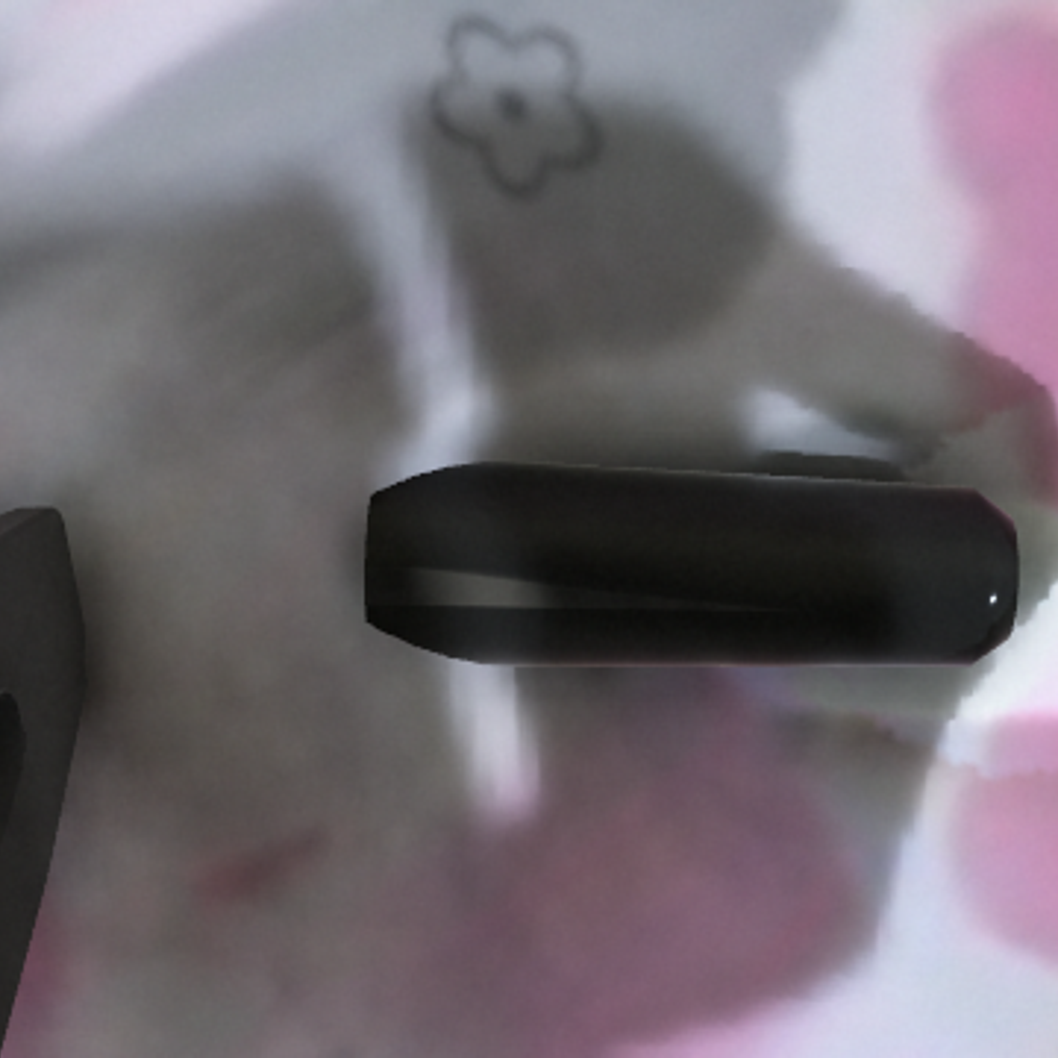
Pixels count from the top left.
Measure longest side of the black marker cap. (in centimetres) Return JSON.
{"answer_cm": 5.0}
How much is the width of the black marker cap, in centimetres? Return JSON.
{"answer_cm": 1.5}
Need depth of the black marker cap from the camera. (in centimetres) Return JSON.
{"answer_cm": 14.0}
